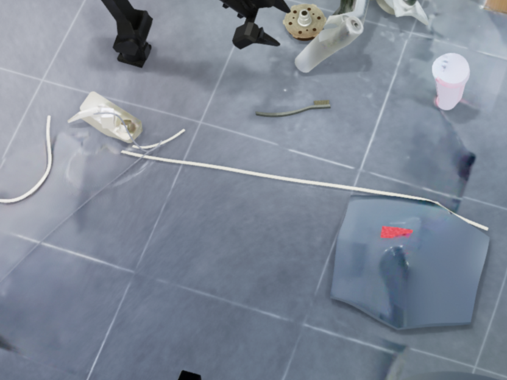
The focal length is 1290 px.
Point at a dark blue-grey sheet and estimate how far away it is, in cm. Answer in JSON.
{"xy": [422, 268], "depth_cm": 272.9}
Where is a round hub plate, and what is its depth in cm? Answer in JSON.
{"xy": [308, 25], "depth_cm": 307.7}
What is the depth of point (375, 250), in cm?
277.2
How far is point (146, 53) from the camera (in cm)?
304.4
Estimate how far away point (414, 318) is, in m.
2.710
